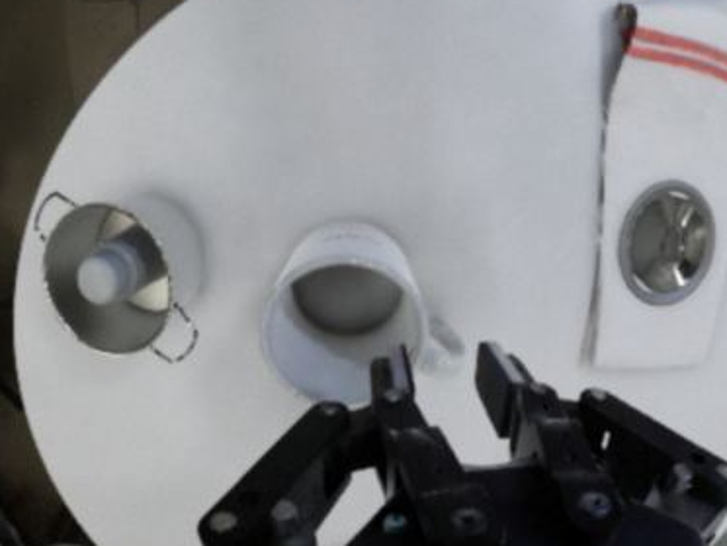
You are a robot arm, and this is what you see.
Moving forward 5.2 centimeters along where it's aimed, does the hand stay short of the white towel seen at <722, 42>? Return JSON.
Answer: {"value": true}
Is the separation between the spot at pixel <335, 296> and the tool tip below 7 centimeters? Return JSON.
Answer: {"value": false}
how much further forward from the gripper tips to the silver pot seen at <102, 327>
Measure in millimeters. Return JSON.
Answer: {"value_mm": 91}
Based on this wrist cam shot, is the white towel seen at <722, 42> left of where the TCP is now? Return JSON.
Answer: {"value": false}
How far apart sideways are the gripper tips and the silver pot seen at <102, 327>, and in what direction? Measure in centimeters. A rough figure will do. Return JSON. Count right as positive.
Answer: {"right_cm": -20}
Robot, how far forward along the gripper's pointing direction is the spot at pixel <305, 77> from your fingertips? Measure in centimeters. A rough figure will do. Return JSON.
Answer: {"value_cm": 13}
